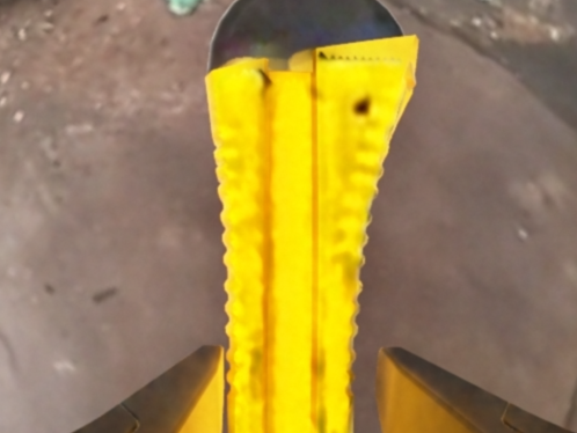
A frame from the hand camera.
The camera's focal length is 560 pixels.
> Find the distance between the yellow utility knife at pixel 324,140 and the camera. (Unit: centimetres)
10.5
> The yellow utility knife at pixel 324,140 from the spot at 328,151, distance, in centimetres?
0.2
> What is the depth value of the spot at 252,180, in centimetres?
10.3
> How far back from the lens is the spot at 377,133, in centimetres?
10.7
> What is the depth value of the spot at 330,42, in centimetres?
10.9
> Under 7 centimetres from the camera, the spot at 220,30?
no
